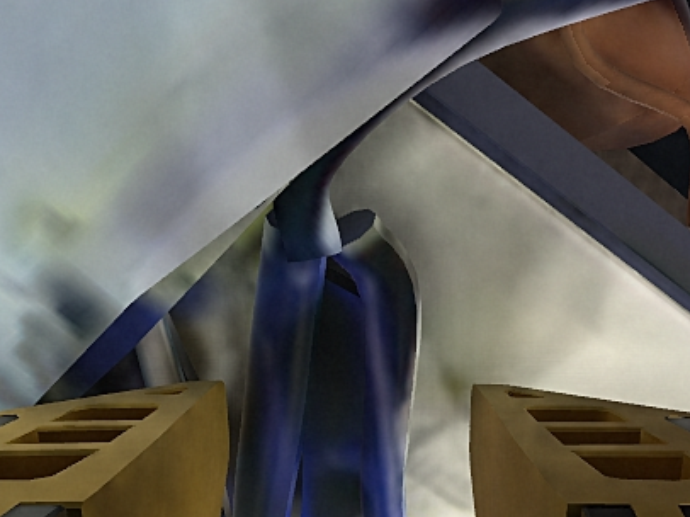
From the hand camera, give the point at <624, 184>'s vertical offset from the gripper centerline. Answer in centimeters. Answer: up by 3.3 centimetres
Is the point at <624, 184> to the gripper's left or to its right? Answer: right
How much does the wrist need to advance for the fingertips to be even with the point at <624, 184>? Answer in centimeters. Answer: 2.8 centimetres
